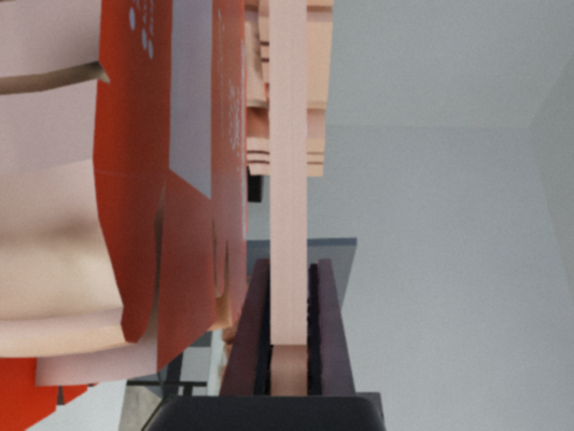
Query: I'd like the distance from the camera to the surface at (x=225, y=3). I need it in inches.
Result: Close to 15.1 in.
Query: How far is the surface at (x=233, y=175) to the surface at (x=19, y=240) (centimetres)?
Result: Looks like 30.4 cm.
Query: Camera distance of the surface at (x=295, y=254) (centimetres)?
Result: It's roughly 11.0 cm from the lens.
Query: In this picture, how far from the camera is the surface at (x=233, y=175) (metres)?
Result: Somewhere near 0.429 m.
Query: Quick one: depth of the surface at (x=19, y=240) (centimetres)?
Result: About 12.8 cm from the camera.
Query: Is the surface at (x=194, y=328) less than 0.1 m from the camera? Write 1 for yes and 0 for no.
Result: 0
